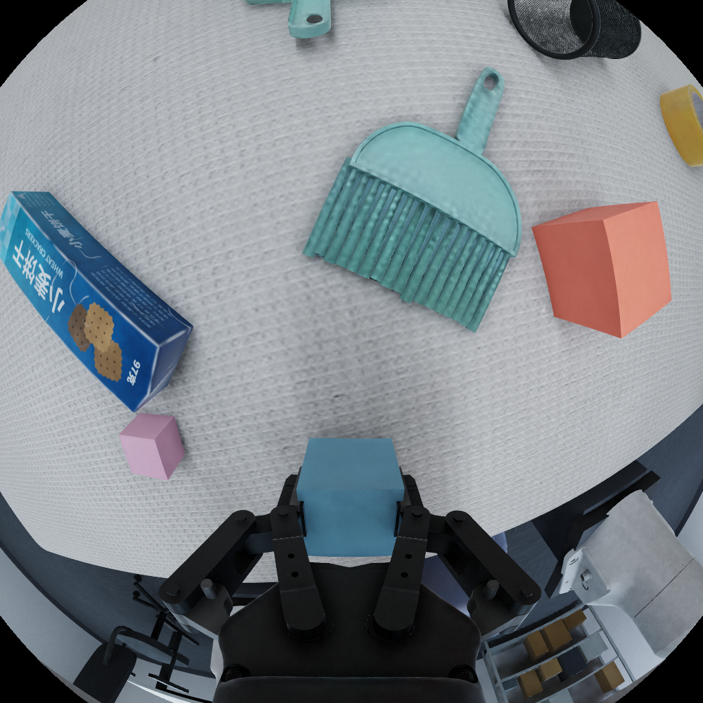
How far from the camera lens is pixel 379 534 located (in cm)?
13.5

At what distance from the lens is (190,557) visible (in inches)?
3.39

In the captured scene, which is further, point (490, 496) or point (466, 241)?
point (490, 496)

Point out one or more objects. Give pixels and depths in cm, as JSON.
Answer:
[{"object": "orange cube", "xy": [610, 259], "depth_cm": 11.4}, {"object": "blue cracker box", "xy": [141, 362], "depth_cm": 14.4}, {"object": "blue cube", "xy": [351, 512], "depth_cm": 13.2}, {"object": "pink cube", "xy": [155, 452], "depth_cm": 16.9}, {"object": "green hand brush", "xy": [443, 257], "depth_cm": 17.4}]

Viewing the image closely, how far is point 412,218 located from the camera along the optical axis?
0.543ft

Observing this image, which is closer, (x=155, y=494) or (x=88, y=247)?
(x=88, y=247)

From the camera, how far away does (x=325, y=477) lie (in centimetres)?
13.9

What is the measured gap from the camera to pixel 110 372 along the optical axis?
144mm

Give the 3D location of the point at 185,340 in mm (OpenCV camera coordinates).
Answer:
(-109, -7, 178)

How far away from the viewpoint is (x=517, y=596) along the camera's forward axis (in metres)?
0.068

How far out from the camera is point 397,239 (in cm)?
16.8

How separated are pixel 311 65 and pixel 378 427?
0.849 ft

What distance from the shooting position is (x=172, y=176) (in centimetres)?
15.3

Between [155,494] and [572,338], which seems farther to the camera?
[155,494]

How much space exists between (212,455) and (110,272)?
0.506 ft

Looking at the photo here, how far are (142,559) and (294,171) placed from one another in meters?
0.444

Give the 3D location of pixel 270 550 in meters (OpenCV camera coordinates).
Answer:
(-0.037, 0.091, 0.115)

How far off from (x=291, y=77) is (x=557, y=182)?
0.664 feet
